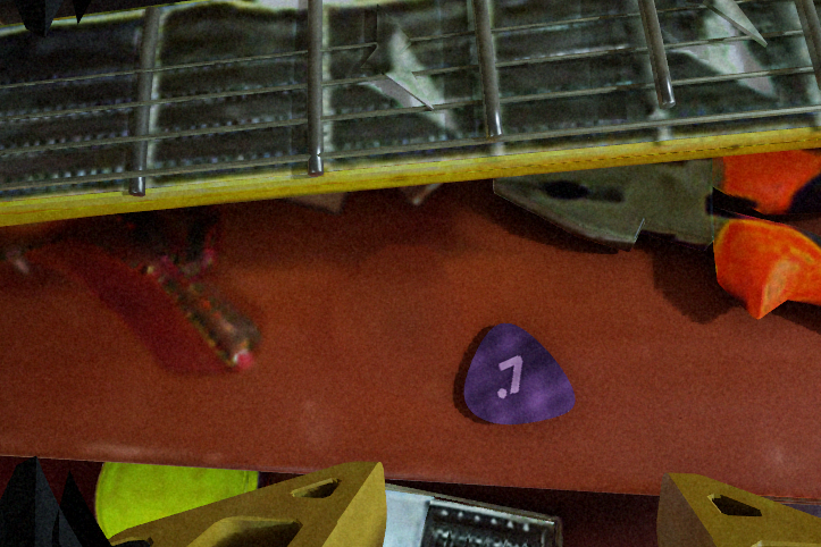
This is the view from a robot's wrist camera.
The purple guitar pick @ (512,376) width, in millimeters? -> Maybe 23 mm.
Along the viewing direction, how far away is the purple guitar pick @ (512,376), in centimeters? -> It's 15.2 cm away.
